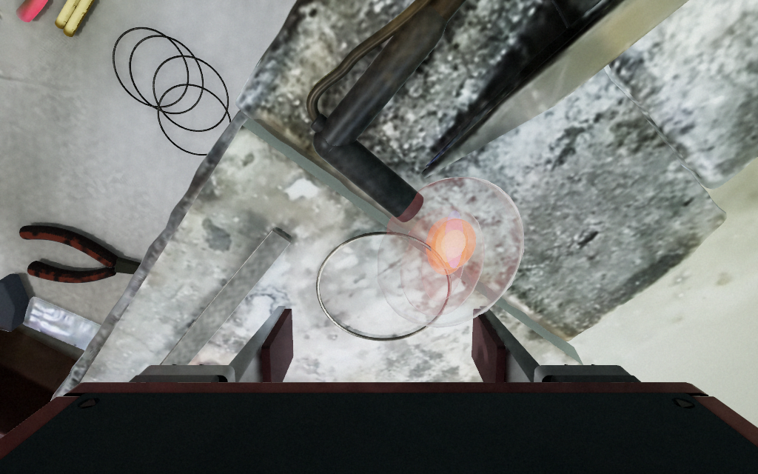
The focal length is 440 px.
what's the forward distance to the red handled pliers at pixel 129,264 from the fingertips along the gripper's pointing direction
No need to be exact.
9 in.
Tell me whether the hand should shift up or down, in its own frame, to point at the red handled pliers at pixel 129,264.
Down.
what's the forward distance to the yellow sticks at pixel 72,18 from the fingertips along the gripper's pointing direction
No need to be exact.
7 in.
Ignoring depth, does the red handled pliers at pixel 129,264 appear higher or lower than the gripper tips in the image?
Higher.
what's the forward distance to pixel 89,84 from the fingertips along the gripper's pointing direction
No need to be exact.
7 in.
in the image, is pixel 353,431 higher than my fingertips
No.
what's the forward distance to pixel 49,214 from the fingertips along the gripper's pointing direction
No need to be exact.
9 in.
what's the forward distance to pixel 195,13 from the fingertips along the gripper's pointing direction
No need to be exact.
7 in.
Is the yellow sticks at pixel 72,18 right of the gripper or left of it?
Left.
